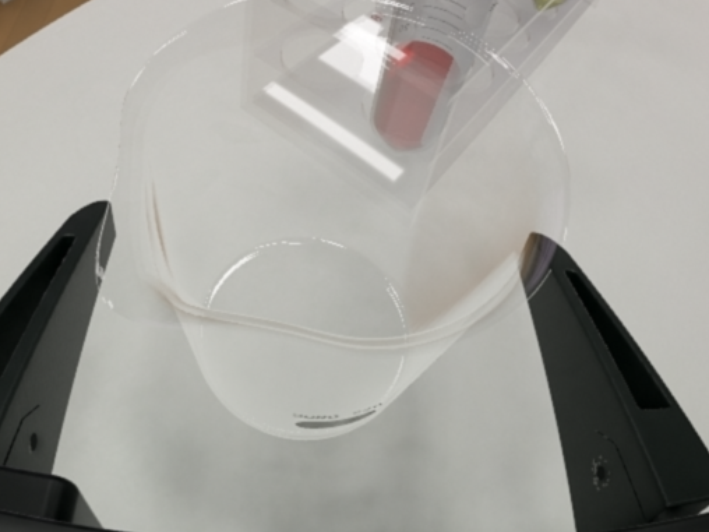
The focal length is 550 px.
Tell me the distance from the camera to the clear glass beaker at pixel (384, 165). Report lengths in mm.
Approximately 145 mm

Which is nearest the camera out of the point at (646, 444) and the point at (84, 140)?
The point at (646, 444)

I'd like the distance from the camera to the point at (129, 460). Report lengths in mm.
Approximately 148 mm

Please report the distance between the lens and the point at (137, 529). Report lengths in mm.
Approximately 139 mm

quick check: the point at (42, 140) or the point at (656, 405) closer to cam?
The point at (656, 405)

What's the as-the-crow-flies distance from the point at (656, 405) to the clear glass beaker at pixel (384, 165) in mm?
Approximately 90 mm

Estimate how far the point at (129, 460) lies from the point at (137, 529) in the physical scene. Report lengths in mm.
Approximately 22 mm

